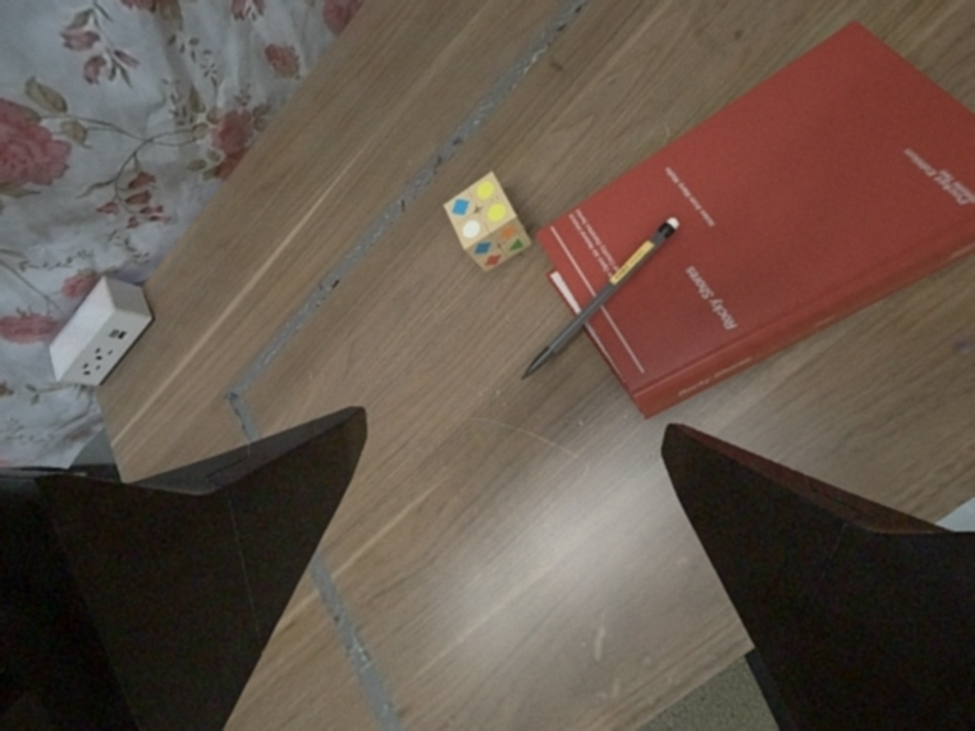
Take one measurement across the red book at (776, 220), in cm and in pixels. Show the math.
True size ≈ 16.1 cm
Edges: (708, 118), (843, 319)
Size in pixels = √((843 − 708)² + (319 − 118)²) = 242 px
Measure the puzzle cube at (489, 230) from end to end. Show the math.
True size ≈ 6.7 cm
Edges: (467, 189), (506, 260)
Size in pixels = √((506 − 467)² + (260 − 189)²) = 81 px
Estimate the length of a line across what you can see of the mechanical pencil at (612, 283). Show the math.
True size ≈ 14.6 cm
Edges: (524, 374), (676, 220)
Size in pixels = √((676 − 524)² + (374 − 220)²) = 216 px
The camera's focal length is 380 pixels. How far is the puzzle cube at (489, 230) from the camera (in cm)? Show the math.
Depth = focal length × true size ÷ size in pixels = 380 × 6.7 ÷ 81 = 31.4 cm
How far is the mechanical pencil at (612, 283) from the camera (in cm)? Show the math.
Depth = focal length × true size ÷ size in pixels = 380 × 14.6 ÷ 216 = 25.7 cm
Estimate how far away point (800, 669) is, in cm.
6.6
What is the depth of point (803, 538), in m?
0.065
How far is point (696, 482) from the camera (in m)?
0.093
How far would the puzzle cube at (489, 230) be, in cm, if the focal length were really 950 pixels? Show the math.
Depth = focal length × true size ÷ size in pixels = 950 × 6.7 ÷ 81 = 78.6 cm
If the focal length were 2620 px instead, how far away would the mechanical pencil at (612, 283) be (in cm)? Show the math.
Depth = focal length × true size ÷ size in pixels = 2620 × 14.6 ÷ 216 = 177.1 cm
